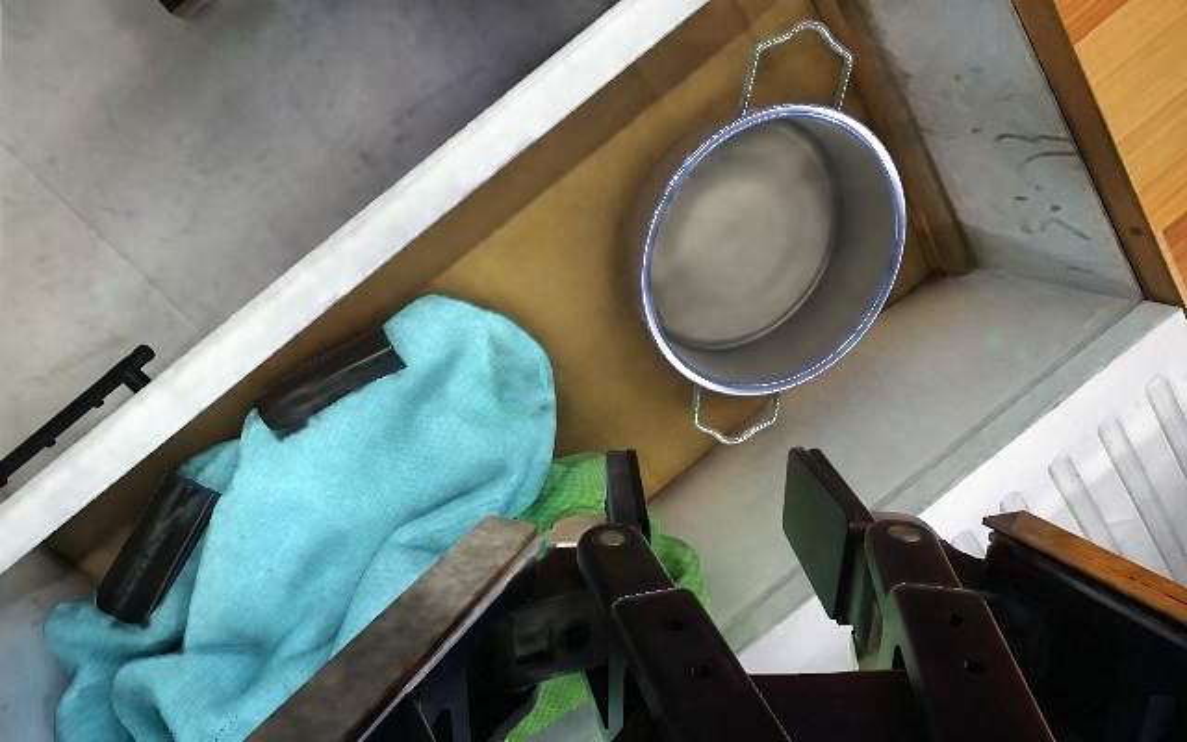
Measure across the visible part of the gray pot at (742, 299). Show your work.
Actual span ≈ 9.8 cm
Opposite edges: (668, 144), (871, 324)
Span in the image = sqrt((871 - 668)^2 + (324 - 144)^2) = 271 px
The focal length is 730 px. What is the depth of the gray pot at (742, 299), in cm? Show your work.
Distance = focal length * actual span / span in the image = 730 * 9.8 / 271 = 26.4 cm
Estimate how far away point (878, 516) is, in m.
0.14
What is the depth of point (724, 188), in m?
0.26
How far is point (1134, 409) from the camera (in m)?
0.22
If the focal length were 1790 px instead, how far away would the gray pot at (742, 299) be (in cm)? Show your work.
Distance = focal length * actual span / span in the image = 1790 * 9.8 / 271 = 64.7 cm
